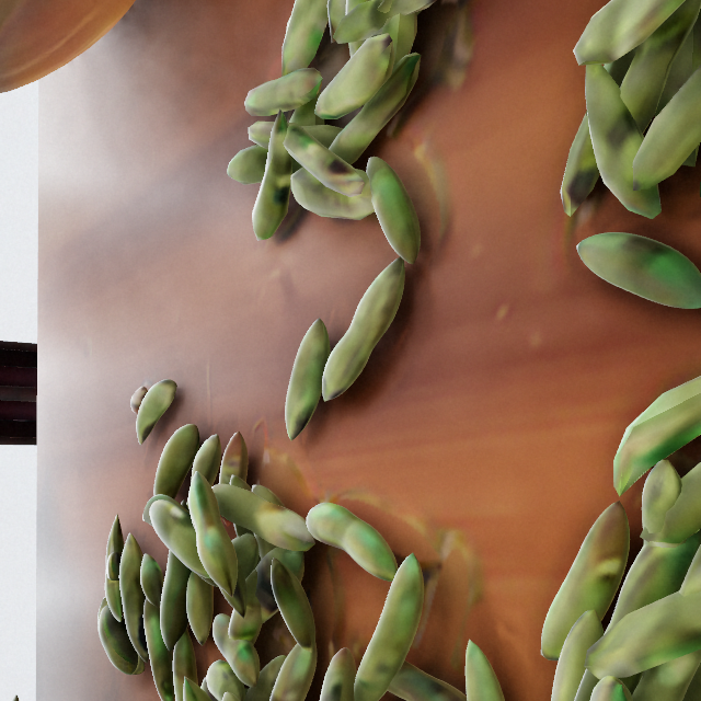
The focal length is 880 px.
Query: how much behind the green pod at (303, 372) is pixel (149, 395)
[mm]
Result: 71
Query: Which of pixel (512, 460) and pixel (245, 56) is the camera farther from?
Result: pixel (245, 56)
Query: Need the closer of pixel (314, 173) and pixel (493, 142) to the camera.
Result: pixel (493, 142)
Query: Pixel (405, 420) is less than 300 millimetres from camera, true? Yes or no?
Result: yes
Query: If I drew a straight line from pixel (245, 56) to the green pod at (303, 372), how long would it be? [mm]
Result: 112
Query: What is the distance between the camera and pixel (644, 516)? [mm]
Result: 141
